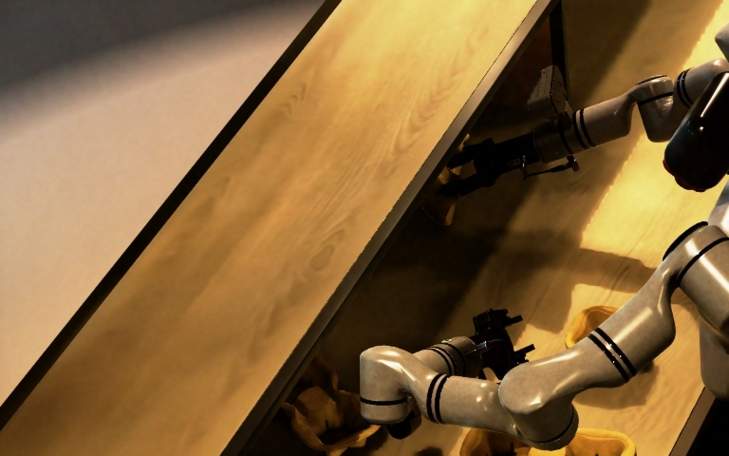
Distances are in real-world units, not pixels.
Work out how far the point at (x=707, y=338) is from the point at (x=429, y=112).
0.57 meters

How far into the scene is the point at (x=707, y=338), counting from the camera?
3.58 meters

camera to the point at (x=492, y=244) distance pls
4.18 meters

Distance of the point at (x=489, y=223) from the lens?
4.22 meters

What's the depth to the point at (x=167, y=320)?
3.62 meters

